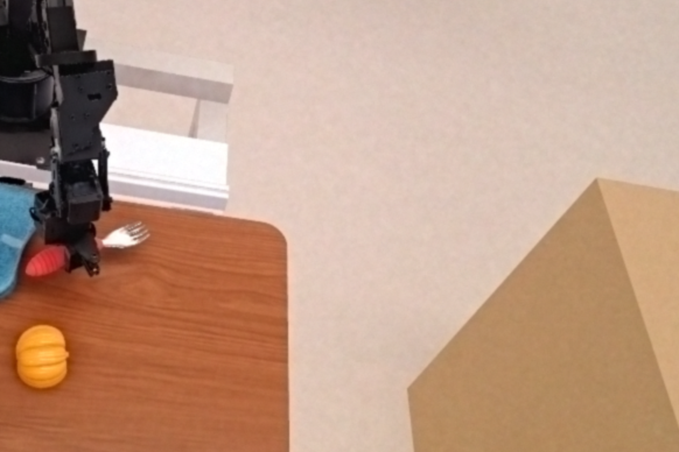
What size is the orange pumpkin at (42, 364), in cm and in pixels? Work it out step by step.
Actual size ≈ 5.9 cm
Opposite edges: (42, 325), (42, 387)
Size in the image = 387 - 325 = 62 px
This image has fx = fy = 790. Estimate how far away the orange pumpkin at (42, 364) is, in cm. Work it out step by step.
Distance from the camera = focal length · actual size / size in the image = 790 · 5.9 / 62 = 75.2 cm
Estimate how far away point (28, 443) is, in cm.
71.8
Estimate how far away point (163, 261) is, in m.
0.869
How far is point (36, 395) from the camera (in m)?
0.746
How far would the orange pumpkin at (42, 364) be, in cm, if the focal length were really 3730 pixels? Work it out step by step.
Distance from the camera = focal length · actual size / size in the image = 3730 · 5.9 / 62 = 355.0 cm
